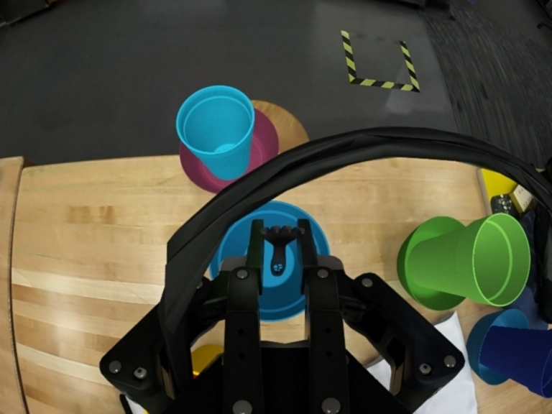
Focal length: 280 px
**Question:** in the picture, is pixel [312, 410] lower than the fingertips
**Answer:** yes

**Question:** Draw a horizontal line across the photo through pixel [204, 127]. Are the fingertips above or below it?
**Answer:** below

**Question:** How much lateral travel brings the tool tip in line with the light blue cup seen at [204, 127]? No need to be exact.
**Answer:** 8cm left

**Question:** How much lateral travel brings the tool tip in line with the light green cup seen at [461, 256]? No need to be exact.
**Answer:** 17cm right

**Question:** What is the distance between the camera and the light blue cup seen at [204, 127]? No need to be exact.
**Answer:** 31cm

